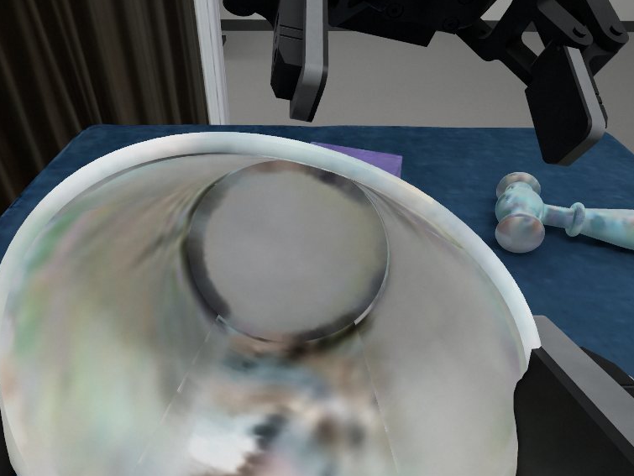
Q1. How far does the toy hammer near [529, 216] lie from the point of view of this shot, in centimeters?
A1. 36.0 centimeters

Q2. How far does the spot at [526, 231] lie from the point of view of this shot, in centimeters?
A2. 36.4 centimeters

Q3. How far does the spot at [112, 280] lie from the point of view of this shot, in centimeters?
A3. 9.7 centimeters

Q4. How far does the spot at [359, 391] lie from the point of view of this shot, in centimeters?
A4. 11.7 centimeters

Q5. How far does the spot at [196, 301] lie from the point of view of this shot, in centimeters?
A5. 13.9 centimeters

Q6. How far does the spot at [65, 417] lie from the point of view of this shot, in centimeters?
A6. 8.1 centimeters

